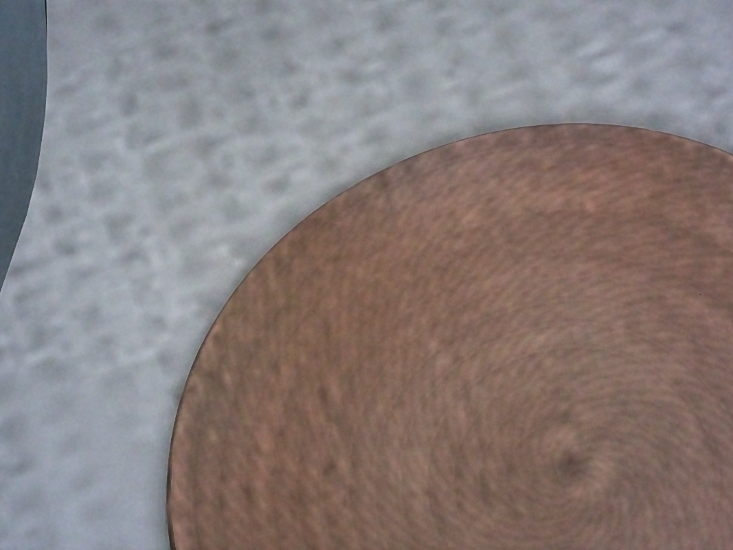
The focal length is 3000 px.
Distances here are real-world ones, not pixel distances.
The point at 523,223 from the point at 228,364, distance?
around 6.6 cm
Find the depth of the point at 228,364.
around 59.7 cm
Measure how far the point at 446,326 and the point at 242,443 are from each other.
around 4.7 cm
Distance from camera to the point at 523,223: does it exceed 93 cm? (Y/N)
N
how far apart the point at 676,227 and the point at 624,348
around 2.8 cm
